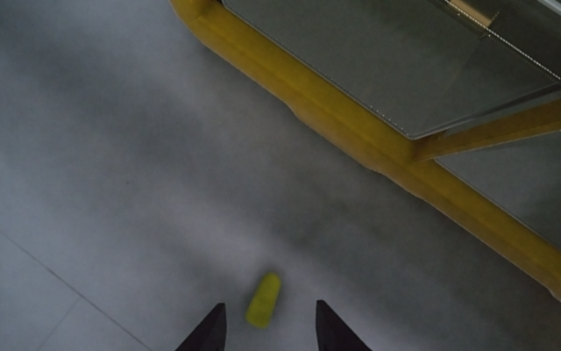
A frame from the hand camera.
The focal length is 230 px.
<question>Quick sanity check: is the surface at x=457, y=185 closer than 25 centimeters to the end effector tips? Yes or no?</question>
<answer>Yes</answer>
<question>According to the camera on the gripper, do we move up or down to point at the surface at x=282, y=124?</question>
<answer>Up</answer>
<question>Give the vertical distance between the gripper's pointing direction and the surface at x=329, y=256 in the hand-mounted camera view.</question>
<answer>Up 0.4 centimeters</answer>
